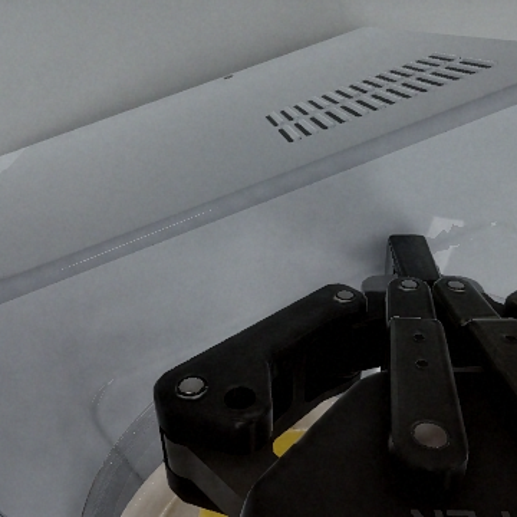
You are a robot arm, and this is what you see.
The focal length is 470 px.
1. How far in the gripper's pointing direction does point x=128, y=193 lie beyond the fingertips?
roughly 16 millimetres
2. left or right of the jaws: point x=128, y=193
left
